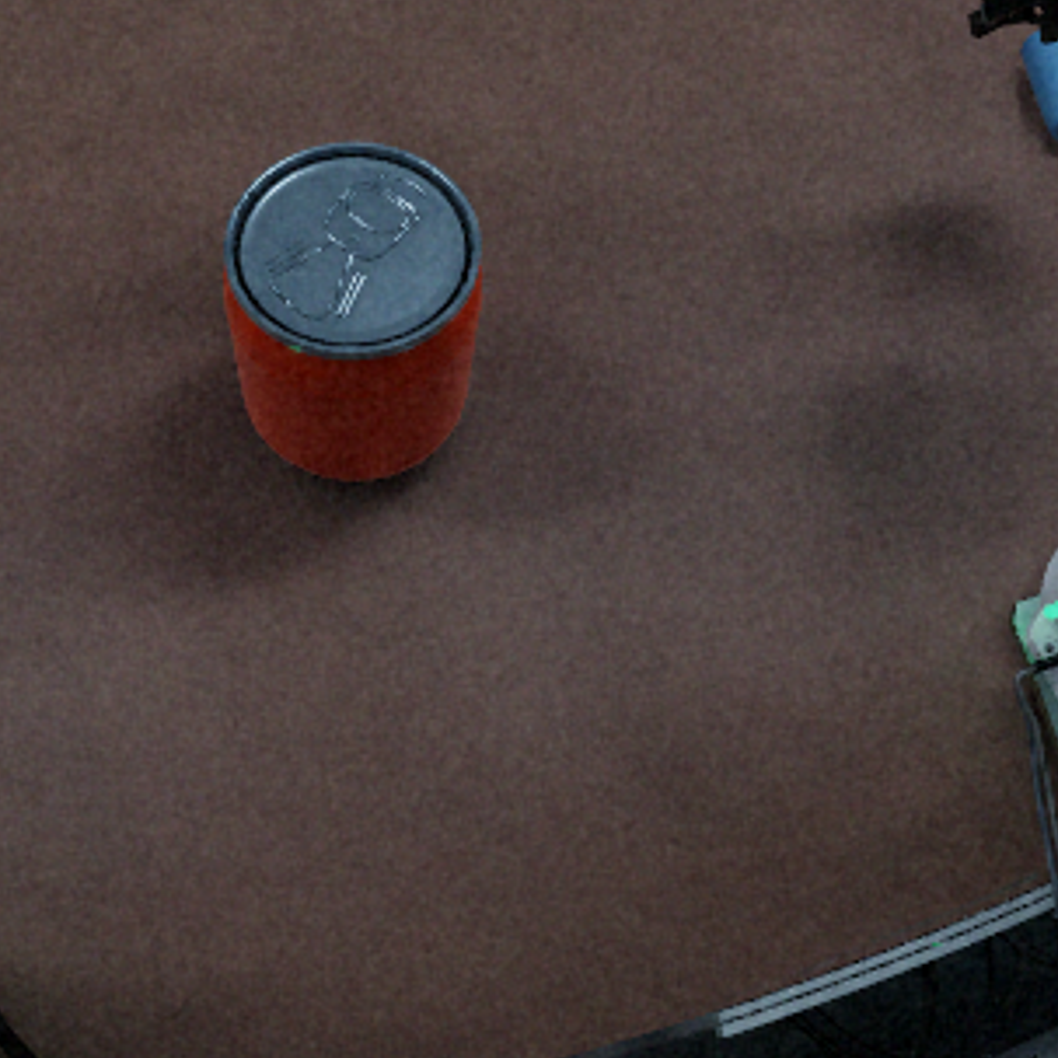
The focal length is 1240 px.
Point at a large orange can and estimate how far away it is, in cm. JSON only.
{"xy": [389, 305], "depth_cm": 78.2}
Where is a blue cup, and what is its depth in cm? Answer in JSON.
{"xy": [1056, 89], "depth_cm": 114.4}
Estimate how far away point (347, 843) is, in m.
0.811
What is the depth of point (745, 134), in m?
1.142
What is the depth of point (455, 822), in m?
0.824
